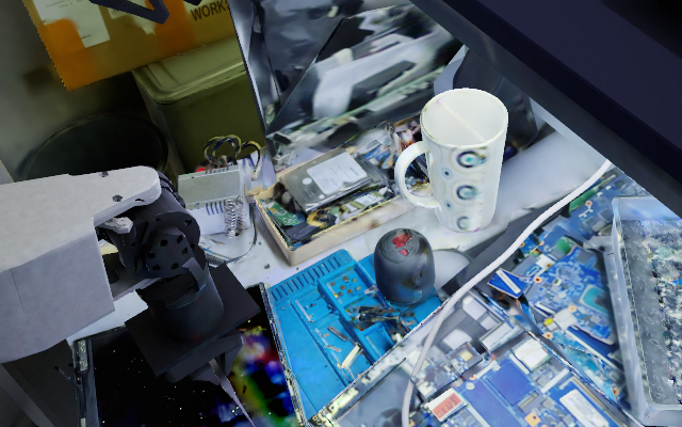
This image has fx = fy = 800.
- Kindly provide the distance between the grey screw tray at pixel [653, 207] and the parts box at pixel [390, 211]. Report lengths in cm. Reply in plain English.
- About 28.6 cm.
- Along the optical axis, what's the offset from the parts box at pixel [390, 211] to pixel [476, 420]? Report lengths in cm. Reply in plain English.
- About -21.7 cm.
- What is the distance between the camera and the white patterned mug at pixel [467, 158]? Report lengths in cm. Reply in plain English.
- About 80.2 cm from the camera.
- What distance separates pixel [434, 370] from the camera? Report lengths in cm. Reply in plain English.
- About 74.0 cm.
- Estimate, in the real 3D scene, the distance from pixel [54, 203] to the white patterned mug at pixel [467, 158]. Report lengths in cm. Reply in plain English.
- 41.1 cm
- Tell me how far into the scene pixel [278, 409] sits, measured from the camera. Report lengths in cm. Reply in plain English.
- Estimated at 78.2 cm.
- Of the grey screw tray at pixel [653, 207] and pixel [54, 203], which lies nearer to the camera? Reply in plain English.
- Pixel [54, 203] is the nearer one.
